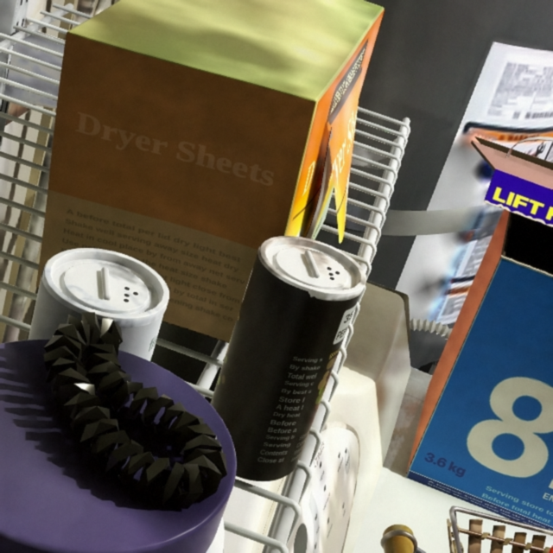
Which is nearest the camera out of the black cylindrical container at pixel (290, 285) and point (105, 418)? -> point (105, 418)
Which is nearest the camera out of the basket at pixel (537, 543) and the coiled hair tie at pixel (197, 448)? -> the coiled hair tie
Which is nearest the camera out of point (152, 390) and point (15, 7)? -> point (152, 390)
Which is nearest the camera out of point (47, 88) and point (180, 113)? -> point (180, 113)
